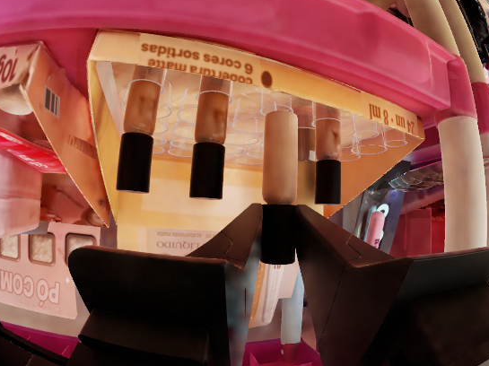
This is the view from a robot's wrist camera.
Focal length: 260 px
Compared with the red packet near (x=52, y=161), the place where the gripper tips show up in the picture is lower.
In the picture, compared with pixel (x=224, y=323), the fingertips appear higher.
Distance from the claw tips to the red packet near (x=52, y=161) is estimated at 15.7 centimetres.
